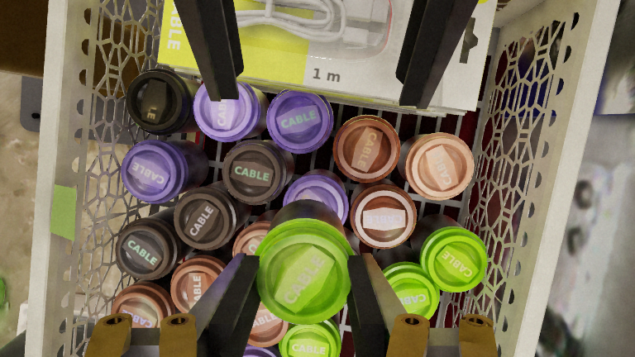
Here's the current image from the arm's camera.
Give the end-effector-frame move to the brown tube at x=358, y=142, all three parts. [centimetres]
It's 3.7 cm to the right, 5.8 cm up and 11.3 cm forward.

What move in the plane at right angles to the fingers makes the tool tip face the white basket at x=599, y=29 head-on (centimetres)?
The offset is 15.7 cm to the right and 12.2 cm up.

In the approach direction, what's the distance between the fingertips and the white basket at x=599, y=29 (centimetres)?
3.8 cm in the pointing direction.

